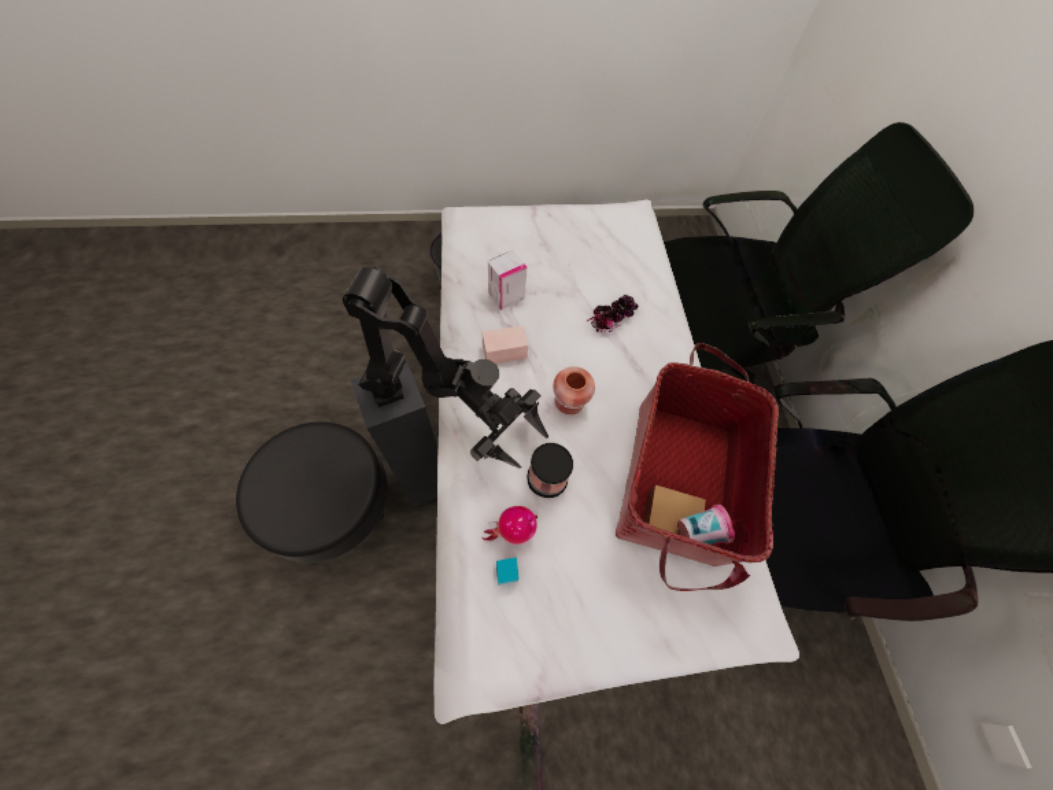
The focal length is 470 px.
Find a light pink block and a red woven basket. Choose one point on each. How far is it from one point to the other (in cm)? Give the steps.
Light pink block: at (498, 351), depth ≈ 113.5 cm
Red woven basket: at (704, 423), depth ≈ 112.9 cm
Gap in the image plane ≈ 52.0 cm
Depth gap = 113.5 − 112.9 = 0.6 cm
Distance = √(gap in the image plane² + depth gap²) = √(52.0² + 0.6²) = 52.0 cm
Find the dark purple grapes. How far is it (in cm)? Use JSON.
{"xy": [614, 314], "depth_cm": 124.9}
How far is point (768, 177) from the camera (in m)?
2.027
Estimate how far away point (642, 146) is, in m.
2.134
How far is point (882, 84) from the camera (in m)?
1.449
